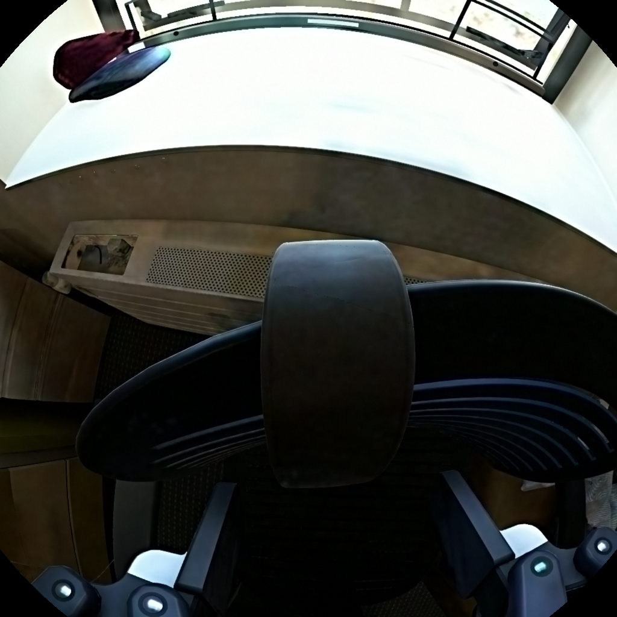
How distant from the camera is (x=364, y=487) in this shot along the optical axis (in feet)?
1.43

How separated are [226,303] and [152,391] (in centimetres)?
33.5

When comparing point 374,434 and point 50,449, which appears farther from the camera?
point 50,449

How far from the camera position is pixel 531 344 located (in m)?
0.09

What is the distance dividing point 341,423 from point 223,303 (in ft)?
1.20

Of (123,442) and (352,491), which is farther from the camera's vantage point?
(352,491)

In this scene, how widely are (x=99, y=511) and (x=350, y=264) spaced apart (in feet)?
4.03

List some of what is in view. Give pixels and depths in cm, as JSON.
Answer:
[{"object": "belt", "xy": [333, 367], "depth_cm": 6.0}, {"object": "black chair", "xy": [118, 438], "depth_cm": 7.4}]

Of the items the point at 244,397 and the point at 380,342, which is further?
the point at 244,397

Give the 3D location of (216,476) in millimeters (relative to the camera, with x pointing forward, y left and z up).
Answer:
(758, 315, -571)

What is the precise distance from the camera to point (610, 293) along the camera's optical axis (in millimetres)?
327

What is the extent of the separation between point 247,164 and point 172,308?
0.35m

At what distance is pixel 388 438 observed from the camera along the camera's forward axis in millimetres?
63

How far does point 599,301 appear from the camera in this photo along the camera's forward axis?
0.37 m

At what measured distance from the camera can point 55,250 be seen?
1.869ft

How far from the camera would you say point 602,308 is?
7.2 cm

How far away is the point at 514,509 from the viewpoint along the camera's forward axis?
38.7cm

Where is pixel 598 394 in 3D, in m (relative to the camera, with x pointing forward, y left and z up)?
(0.097, -0.194, -0.057)
